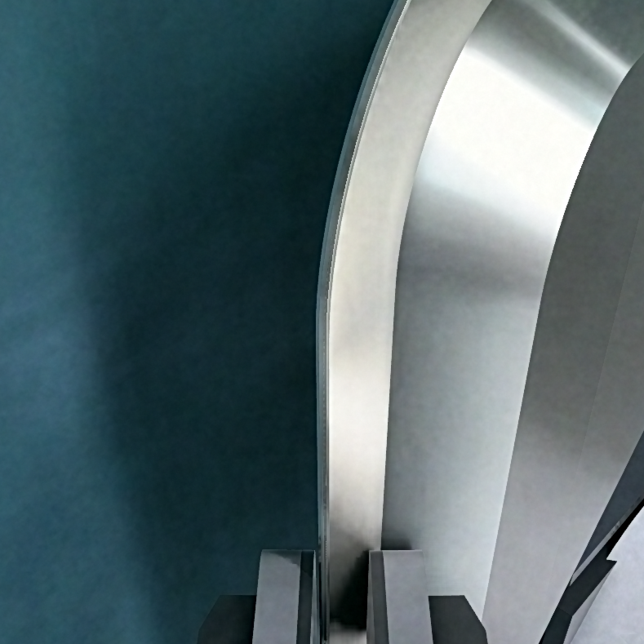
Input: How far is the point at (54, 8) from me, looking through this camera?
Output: The z-distance from the camera to the point at (54, 8) is 10.5 centimetres.
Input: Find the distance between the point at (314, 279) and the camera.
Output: The camera is separated from the point at (314, 279) by 16.7 centimetres.
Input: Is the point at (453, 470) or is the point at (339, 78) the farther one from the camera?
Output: Of the point at (453, 470) and the point at (339, 78), the one farther from the camera is the point at (339, 78).
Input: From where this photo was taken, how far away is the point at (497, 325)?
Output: The picture puts the point at (497, 325) at a depth of 9.7 centimetres.
